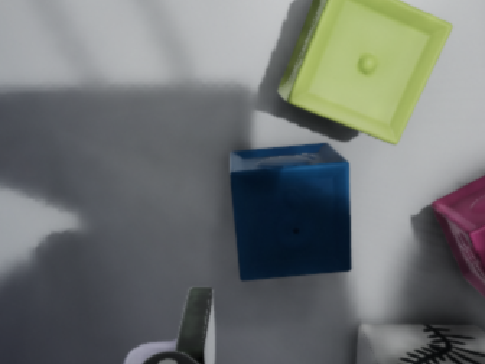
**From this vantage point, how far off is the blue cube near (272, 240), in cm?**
approximately 25.3 centimetres

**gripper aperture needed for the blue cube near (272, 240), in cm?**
approximately 5.4 centimetres

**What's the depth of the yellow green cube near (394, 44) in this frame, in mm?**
approximately 226 millimetres

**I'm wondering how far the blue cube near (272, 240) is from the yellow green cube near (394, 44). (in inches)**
approximately 4.0 inches

